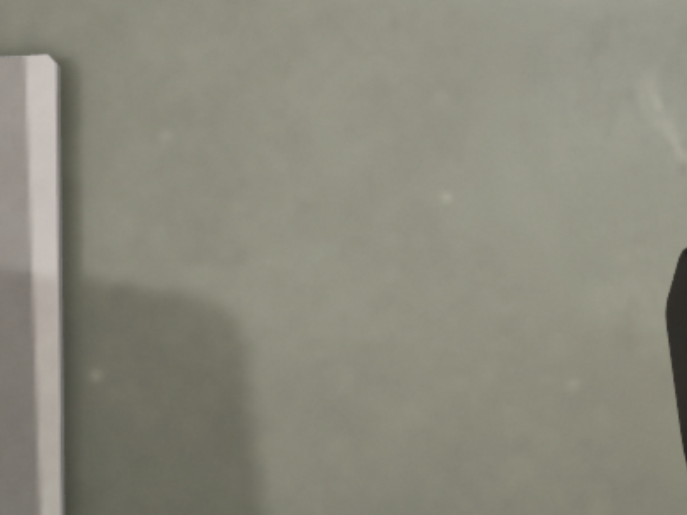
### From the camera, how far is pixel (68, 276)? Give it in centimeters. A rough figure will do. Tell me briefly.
Pixel (68, 276) sits about 59 centimetres away.

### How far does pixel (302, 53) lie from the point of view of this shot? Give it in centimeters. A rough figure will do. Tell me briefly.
Pixel (302, 53) sits about 60 centimetres away.

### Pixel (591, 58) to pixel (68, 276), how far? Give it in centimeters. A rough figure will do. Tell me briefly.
About 26 centimetres.

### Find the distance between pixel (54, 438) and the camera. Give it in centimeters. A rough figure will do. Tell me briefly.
It's roughly 57 centimetres from the lens.

